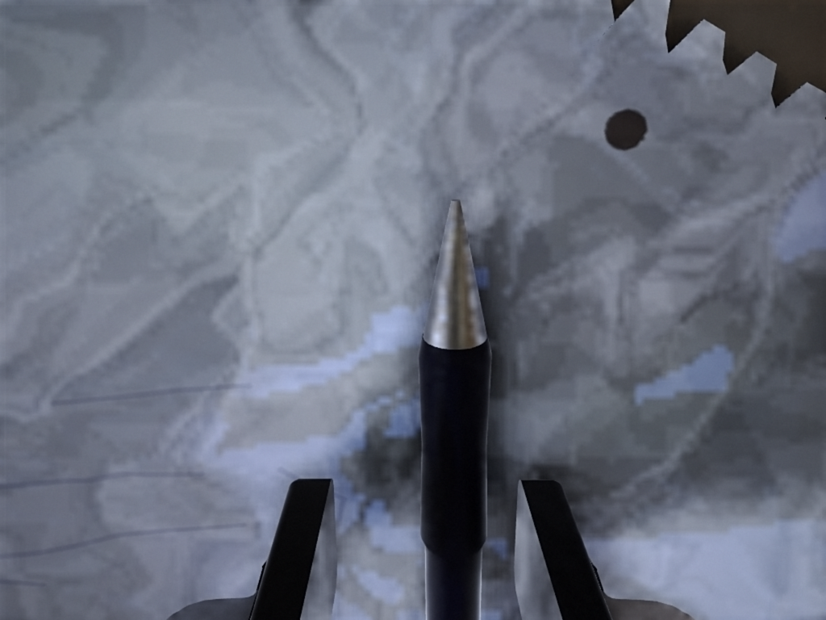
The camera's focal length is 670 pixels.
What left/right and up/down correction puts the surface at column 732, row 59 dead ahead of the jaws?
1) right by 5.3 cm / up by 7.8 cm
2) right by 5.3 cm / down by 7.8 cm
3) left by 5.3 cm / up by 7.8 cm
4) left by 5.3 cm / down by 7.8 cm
1
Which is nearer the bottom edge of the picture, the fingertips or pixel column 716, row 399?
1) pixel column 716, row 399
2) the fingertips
2
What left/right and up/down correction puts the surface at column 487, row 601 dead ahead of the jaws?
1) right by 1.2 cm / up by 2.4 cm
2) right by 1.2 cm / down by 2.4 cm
2
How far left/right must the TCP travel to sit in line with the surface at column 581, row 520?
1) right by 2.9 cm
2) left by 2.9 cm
1
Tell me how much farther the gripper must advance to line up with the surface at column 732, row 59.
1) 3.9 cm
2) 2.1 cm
2
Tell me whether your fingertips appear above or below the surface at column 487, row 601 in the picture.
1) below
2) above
2
